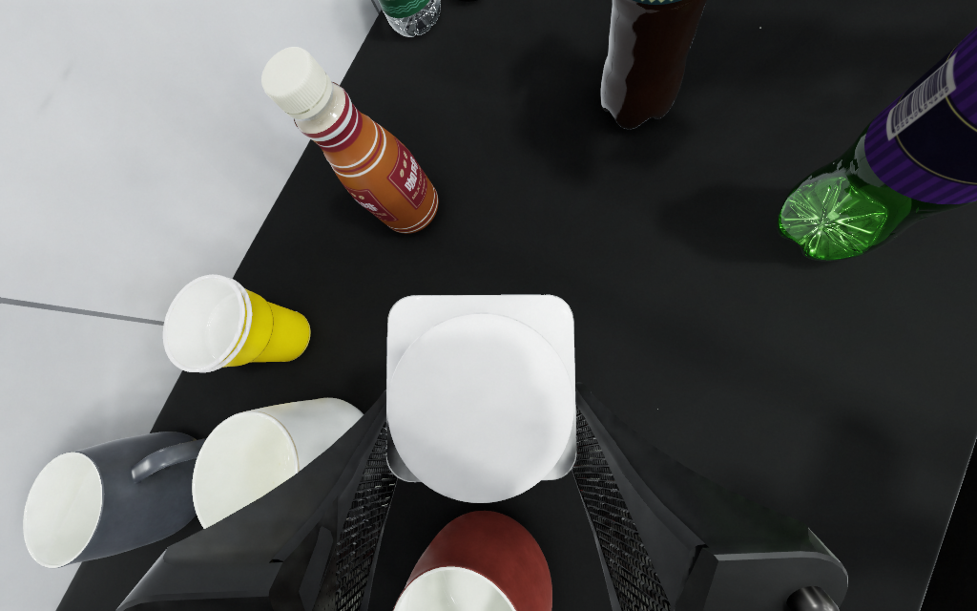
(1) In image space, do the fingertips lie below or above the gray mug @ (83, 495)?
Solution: Above
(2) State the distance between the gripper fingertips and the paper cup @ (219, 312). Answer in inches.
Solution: 11.8 inches
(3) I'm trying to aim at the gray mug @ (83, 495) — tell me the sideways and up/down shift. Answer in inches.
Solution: Left 13.5 inches, down 7.4 inches
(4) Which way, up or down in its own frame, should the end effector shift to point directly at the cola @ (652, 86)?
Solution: Up
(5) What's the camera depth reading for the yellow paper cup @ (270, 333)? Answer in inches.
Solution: 11.7 inches
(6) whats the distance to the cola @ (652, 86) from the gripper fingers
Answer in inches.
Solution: 10.8 inches
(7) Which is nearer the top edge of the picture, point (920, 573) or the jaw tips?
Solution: The jaw tips
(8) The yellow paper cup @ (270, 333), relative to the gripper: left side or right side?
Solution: Left
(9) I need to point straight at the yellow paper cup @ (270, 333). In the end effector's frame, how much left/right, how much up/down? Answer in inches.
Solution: Left 6.8 inches, down 2.1 inches
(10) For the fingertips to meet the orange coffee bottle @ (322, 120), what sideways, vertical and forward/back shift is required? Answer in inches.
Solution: Left 3.7 inches, up 4.0 inches, forward 5.5 inches
